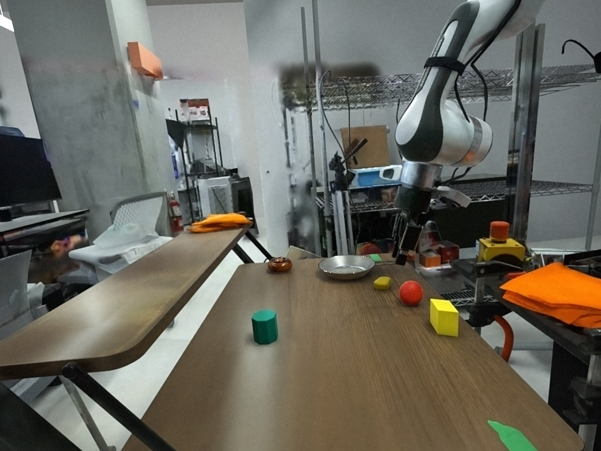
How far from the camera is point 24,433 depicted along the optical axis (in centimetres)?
25.6

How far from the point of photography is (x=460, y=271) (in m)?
0.73

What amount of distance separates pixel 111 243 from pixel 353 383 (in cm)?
189.5

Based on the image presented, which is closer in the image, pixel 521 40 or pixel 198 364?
pixel 198 364

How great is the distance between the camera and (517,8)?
483 mm

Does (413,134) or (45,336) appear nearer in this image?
(45,336)

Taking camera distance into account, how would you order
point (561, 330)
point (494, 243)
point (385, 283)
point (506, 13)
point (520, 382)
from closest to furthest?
point (520, 382), point (561, 330), point (506, 13), point (385, 283), point (494, 243)

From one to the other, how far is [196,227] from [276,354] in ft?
1.36

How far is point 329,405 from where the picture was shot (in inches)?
14.10

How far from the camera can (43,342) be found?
300mm

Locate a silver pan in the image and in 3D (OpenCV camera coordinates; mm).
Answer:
(340, 271), at (99, 115, 774)

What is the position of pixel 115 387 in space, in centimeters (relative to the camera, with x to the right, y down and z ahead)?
(-87.3, 76.8, 151.6)

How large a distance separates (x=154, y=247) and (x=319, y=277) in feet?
4.76

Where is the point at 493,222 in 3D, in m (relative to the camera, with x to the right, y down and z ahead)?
(0.434, -0.005, 0.703)

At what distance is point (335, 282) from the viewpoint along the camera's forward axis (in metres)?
0.72

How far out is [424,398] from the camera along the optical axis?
355 mm

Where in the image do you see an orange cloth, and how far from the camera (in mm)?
(600, 307), 453 mm

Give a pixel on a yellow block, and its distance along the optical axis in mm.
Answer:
(442, 318), 470 mm

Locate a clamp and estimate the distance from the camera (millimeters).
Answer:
(477, 315), 635 millimeters

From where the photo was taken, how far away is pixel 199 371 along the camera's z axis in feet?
1.45

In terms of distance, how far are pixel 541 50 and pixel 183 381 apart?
3.065 ft
